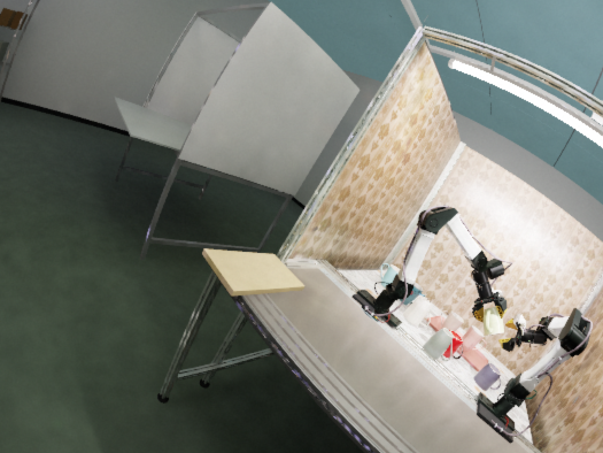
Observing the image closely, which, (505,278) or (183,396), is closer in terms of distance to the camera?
(183,396)

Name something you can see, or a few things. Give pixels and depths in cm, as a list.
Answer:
- light tan slab (259,275): 73.3 cm
- purple gray mug (480,377): 82.0 cm
- light green mug (492,316): 82.9 cm

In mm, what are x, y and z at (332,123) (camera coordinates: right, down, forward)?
(242, -813, 2119)

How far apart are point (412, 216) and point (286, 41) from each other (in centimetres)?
132.4

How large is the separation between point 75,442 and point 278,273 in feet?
3.221

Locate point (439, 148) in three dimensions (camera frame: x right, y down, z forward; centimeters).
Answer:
(73.6, -42.0, 134.9)

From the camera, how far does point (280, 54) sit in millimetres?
1480

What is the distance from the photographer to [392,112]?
905mm

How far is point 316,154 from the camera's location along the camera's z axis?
221.5 cm

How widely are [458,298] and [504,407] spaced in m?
0.912

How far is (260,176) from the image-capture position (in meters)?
1.970

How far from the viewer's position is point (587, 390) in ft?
1.739

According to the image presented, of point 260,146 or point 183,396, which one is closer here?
point 183,396

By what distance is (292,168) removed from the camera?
2.133 meters

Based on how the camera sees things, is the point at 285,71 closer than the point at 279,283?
No

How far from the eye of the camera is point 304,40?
4.954 feet

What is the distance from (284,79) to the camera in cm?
161.1

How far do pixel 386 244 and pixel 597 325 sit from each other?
1305 mm
